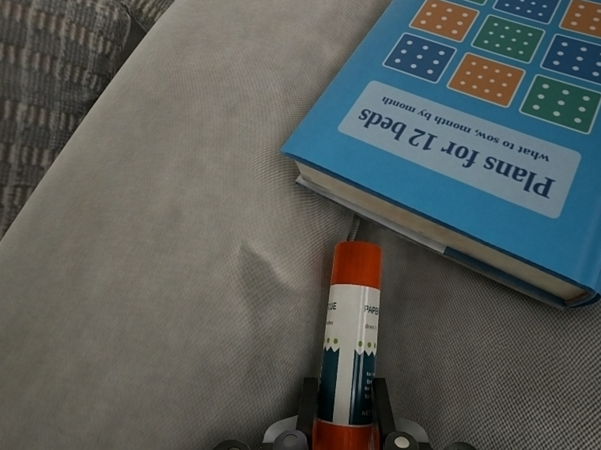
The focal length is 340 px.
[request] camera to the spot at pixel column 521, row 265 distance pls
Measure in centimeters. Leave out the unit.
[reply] 14.7
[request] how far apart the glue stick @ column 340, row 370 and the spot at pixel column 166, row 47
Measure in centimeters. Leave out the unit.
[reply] 28.4
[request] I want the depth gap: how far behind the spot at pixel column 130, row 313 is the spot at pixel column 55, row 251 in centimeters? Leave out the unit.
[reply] 3.9
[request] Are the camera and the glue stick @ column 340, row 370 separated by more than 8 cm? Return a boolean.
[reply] true
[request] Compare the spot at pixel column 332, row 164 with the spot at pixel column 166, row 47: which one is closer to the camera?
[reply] spot at pixel column 332, row 164
